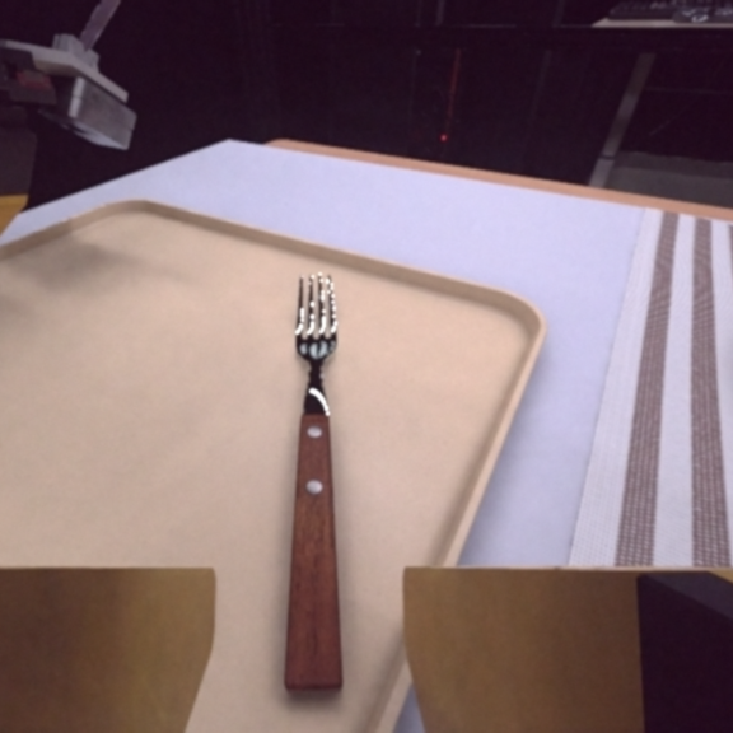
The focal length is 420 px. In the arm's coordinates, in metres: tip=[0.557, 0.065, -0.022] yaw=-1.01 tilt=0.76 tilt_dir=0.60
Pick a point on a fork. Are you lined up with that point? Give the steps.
Fork: at (323, 638)
Where the gripper would land if lowered straight down: (319, 676)
Error right in the picture ≈ 0.001 m
Error up in the picture ≈ 0.009 m
Picture right, in the arm's axes = (cos(yaw), sin(yaw)) = (cos(-1.01), sin(-1.01)) = (0.532, -0.847)
Picture up, in the arm's axes = (-sin(yaw), cos(yaw)) = (0.847, 0.532)
Move = error right × picture right + error up × picture up = 0.001 × (0.532, -0.847) + 0.009 × (0.847, 0.532) = (0.008, 0.004) m
New position = tip + move = (0.557, 0.065) + (0.008, 0.004) = (0.565, 0.069) m
Length of the move = √(0.008² + 0.004²) = 0.009 m
Lined up (within 0.02 m)? 0.009 < 0.02, so yes
